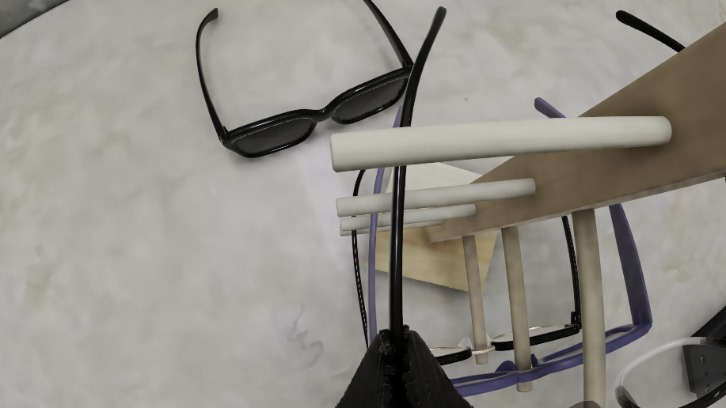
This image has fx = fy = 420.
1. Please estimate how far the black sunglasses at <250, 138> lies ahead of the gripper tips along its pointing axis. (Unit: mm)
199 millimeters
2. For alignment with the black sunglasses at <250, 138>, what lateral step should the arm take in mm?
left: 95 millimeters
